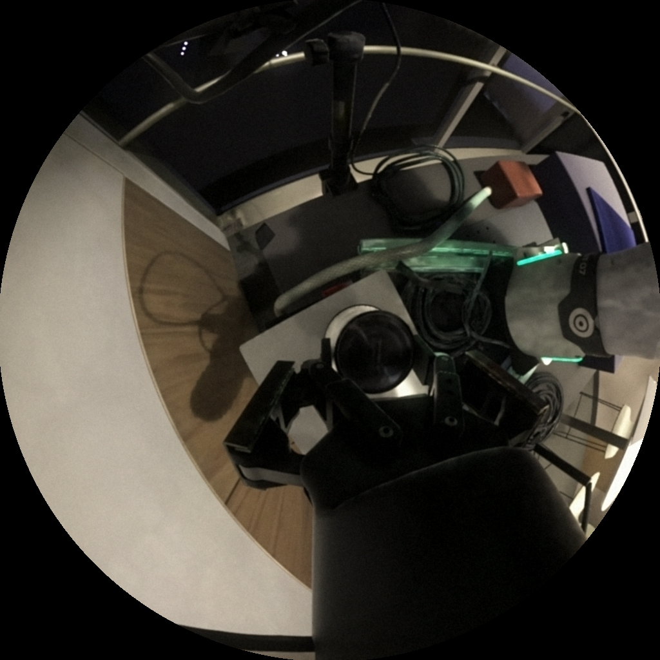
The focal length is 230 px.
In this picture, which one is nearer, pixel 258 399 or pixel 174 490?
pixel 258 399

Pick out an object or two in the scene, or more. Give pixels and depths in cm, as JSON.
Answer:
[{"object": "cable coil", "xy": [458, 203], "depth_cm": 28.9}, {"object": "red box", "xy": [512, 182], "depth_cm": 23.6}]

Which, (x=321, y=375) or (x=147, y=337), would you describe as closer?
(x=321, y=375)

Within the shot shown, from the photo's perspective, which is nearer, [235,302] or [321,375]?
[321,375]

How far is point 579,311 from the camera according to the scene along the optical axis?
5.14 inches

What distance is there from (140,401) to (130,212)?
0.502 m

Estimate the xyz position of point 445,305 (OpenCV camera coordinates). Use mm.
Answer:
(169, -36, 304)

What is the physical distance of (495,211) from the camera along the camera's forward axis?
0.998ft

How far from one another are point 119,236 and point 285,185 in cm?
115.5

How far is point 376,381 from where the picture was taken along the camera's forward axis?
0.147 meters

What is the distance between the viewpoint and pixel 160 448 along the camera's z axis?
30.7 cm

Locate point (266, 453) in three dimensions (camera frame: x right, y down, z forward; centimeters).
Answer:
(-2.2, 4.3, 6.9)

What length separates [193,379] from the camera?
0.521m

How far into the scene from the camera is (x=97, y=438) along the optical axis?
0.185 metres

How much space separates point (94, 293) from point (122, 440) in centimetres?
27.1

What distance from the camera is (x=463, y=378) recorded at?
11.6 centimetres

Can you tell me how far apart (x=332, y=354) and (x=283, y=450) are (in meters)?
0.097

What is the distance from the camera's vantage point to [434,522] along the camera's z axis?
27mm
